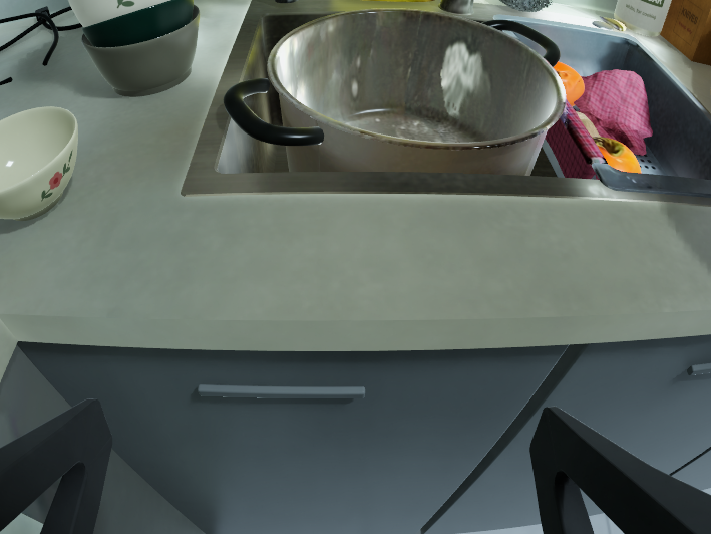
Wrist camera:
Work out how far the spot at (x=312, y=457) is from the camera's viewpoint.
[A] 13 cm
[B] 50 cm
[C] 26 cm
=> B
Quick sanity check: the white floral bowl seen at (x=36, y=145) more than 52 cm out from the camera?
[A] No
[B] Yes
=> A
I want to know how far the silver steel pot seen at (x=350, y=82) is from the camera.
[A] 61 cm
[B] 31 cm
=> A
does the camera sit more than 20 cm from the spot at (x=673, y=191)
[A] No
[B] Yes
=> B
Now determine: the spot at (x=10, y=519) or the spot at (x=238, y=419), which is farther from the camera?
[A] the spot at (x=10, y=519)
[B] the spot at (x=238, y=419)
=> B
Distance of the spot at (x=10, y=519) relative to the silver steel pot seen at (x=350, y=82)?
[A] 94 cm
[B] 41 cm
[C] 142 cm
[D] 62 cm
=> D
Work out how far the spot at (x=413, y=416) is from the camera's viewpoint.
[A] 65 cm
[B] 43 cm
=> B
The spot at (x=208, y=450) — depth?
[A] 49 cm
[B] 75 cm
=> A
